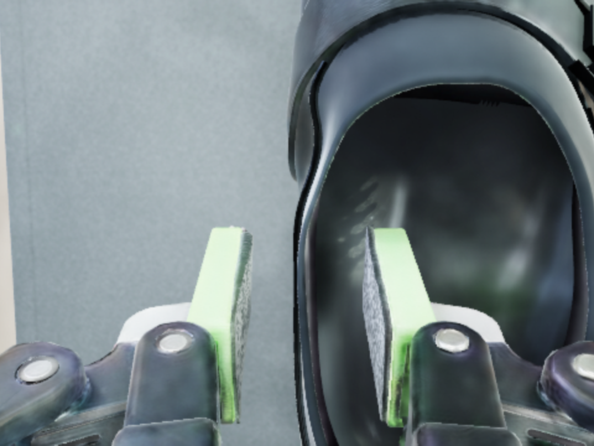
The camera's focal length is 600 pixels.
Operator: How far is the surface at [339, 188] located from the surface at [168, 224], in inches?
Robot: 3.3 in
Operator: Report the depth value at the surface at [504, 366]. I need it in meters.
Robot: 0.094 m
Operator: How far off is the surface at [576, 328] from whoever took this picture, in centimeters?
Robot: 15.4 cm
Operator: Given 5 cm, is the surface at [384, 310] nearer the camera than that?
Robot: no
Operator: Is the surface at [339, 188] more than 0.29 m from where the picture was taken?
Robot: no
